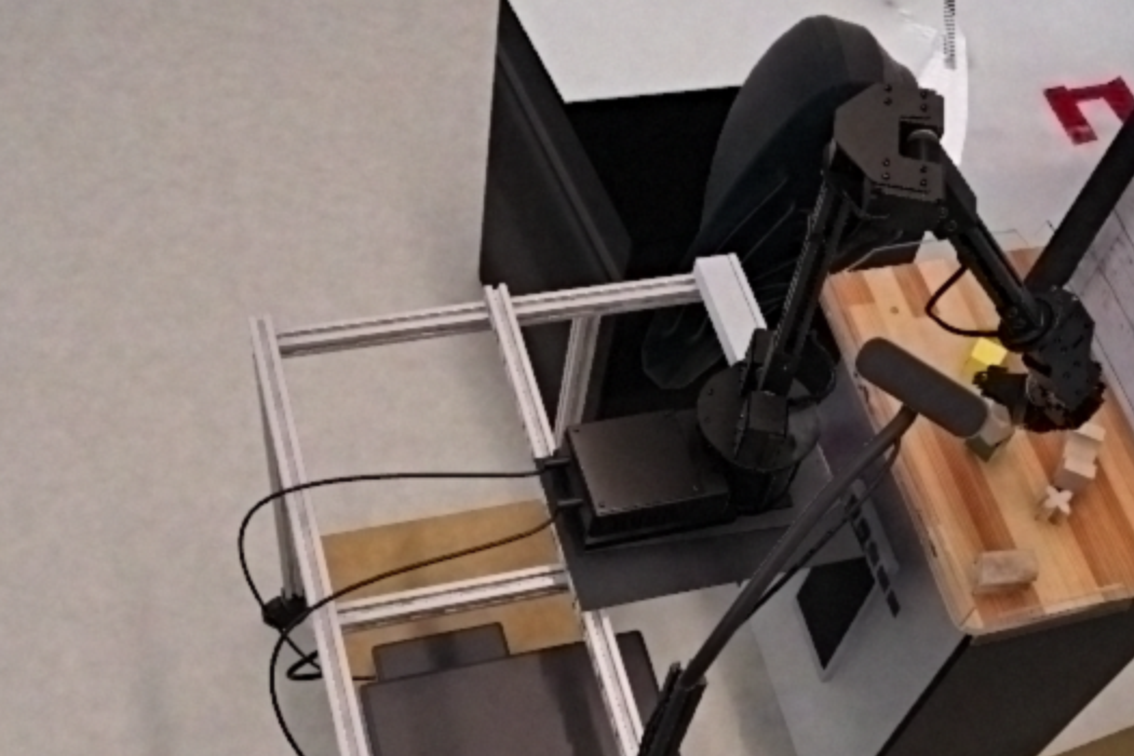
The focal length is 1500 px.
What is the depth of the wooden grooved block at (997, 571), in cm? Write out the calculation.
Real size ≈ 5.7 cm
Endpoints: (972, 574), (1038, 568)
Size in the image = √((1038 − 972)² + (574 − 568)²) = 66 px
Depth = focal length × real size ÷ size in the image = 1500 × 5.7 ÷ 66 = 129.5 cm
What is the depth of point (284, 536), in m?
1.599
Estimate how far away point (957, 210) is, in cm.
98.9
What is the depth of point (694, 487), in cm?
121.4
